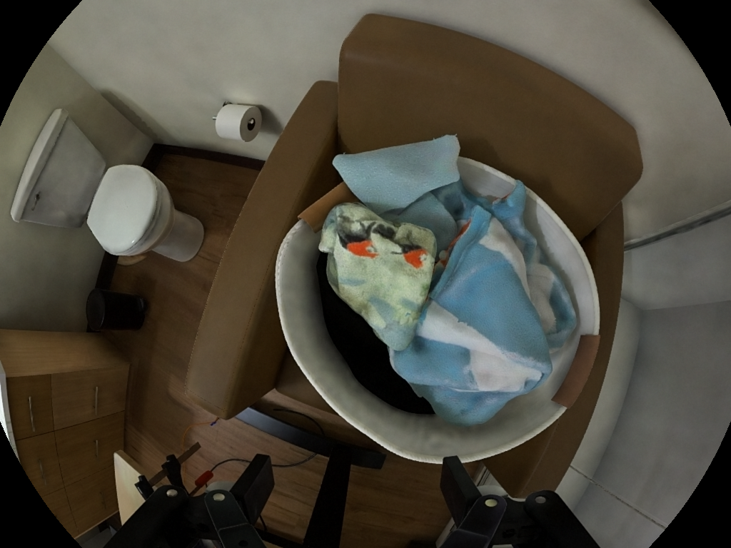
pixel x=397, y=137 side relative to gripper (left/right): right
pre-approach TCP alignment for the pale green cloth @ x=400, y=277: right by 43 millimetres, up by 118 millimetres
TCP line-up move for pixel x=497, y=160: right by 220 millimetres, up by 315 millimetres
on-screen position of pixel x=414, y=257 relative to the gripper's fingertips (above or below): above
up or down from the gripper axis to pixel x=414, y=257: up
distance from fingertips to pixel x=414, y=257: 217 millimetres
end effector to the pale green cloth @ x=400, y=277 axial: 166 millimetres
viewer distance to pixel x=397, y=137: 414 millimetres
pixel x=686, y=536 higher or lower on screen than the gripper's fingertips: lower
